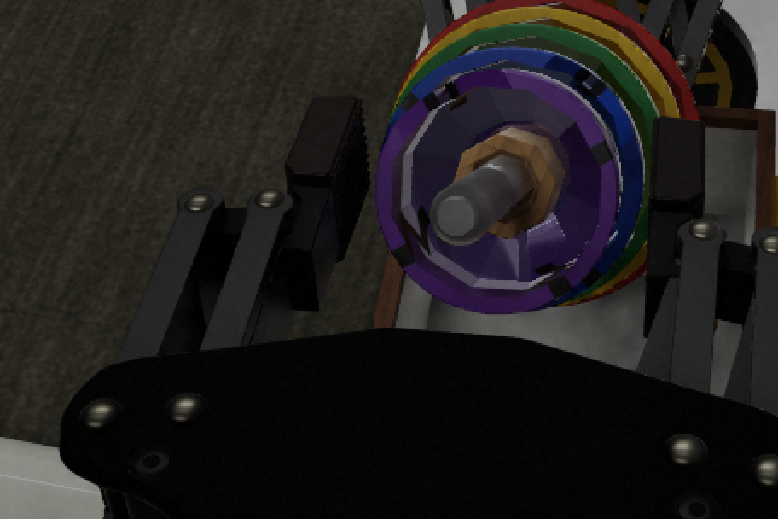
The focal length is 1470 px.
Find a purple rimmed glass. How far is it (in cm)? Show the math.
Pixel: (533, 267)
Edges: (375, 191), (620, 191)
Size in the image = 620 - 375 = 245 px
Physical size ≈ 3.8 cm
Depth = focal length × physical size / size in the image = 1470 × 3.8 / 245 = 22.8 cm
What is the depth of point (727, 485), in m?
0.17
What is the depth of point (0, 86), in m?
1.63
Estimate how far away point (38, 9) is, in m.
1.71
